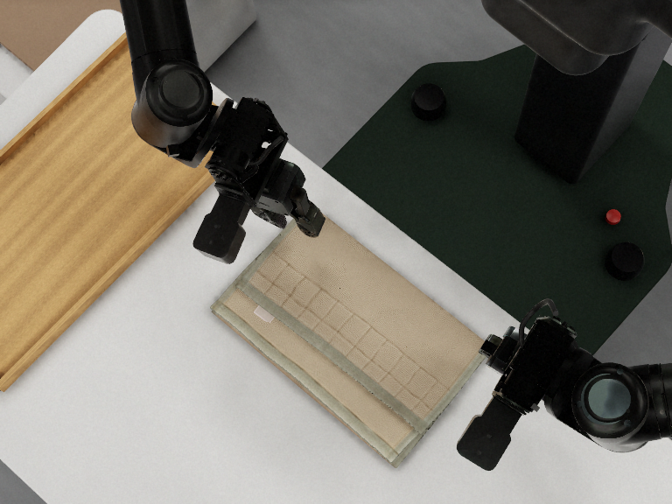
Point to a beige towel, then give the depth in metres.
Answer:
[331,335], 1.498 metres

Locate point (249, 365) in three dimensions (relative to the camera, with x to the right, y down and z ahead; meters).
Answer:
(-0.119, 0.156, 1.518)

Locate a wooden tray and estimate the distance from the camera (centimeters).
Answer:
(136, 247), 155.1 centimeters

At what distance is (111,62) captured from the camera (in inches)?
65.33

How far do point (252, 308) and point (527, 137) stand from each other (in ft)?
2.452

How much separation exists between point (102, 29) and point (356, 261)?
0.543m

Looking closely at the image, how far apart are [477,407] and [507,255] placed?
58.3 centimetres

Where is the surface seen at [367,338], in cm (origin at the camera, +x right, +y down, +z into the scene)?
(4.2, 11.7, 149.6)

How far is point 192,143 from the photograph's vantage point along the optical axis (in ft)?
4.309

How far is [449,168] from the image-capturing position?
207.3cm

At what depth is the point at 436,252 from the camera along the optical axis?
2026 mm

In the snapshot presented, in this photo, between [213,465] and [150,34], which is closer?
[150,34]

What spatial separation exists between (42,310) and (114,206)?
0.589 feet

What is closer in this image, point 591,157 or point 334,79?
point 591,157

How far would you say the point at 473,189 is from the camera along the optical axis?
205.9cm

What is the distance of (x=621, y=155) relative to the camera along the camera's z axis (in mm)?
2065

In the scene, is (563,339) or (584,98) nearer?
(563,339)

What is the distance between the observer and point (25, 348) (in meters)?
1.533

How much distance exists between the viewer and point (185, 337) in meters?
1.534
